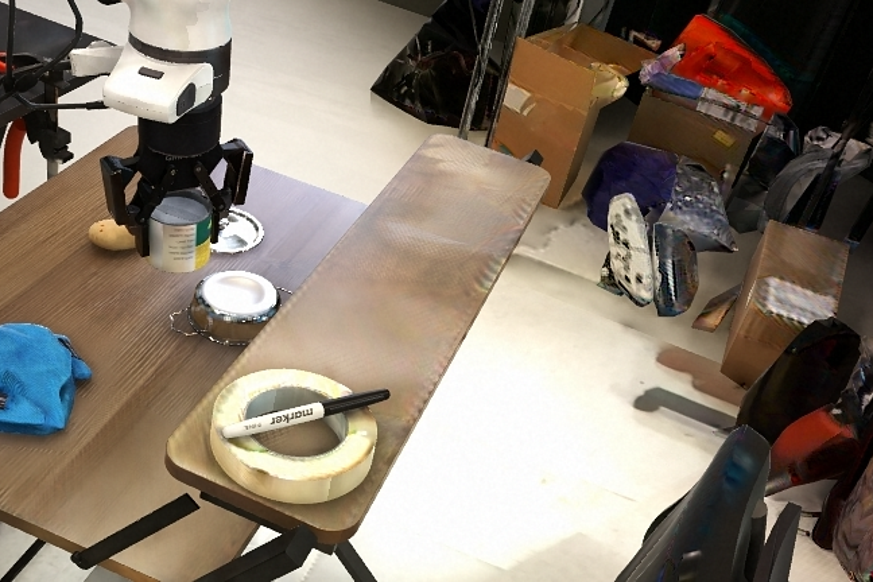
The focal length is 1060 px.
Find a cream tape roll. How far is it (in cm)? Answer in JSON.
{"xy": [318, 487], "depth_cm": 73.1}
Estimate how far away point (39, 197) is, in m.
1.212
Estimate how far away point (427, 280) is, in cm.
99.0
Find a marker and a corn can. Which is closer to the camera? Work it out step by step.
Marker: at (295, 416), depth ≈ 75.8 cm
Corn can: at (194, 239), depth ≈ 101.8 cm
Depths: 75.8 < 101.8
Closer to the camera: marker
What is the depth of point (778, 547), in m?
0.879
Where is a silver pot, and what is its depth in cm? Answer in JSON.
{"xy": [236, 306], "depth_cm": 106.3}
